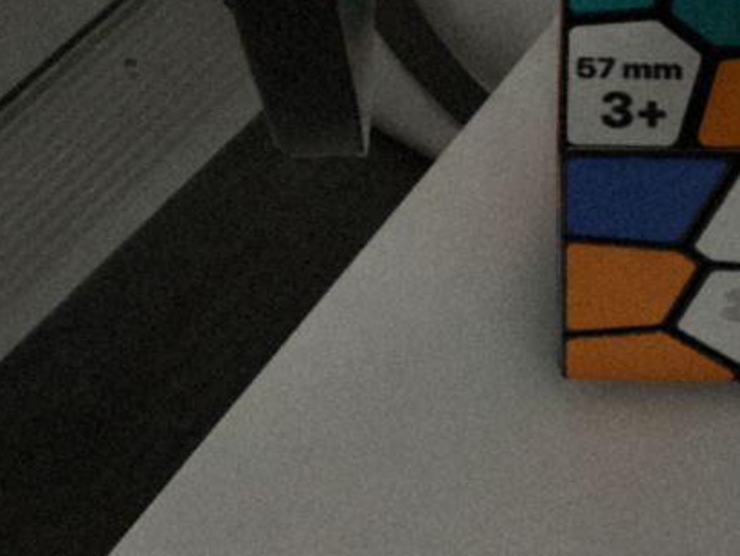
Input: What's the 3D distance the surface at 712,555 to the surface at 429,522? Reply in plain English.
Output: Around 1.6 inches, point to point.
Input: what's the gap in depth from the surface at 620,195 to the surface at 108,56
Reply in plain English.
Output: 44.6 inches farther.
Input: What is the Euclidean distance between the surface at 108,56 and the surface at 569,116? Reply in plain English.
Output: Straight line: 45.7 inches.
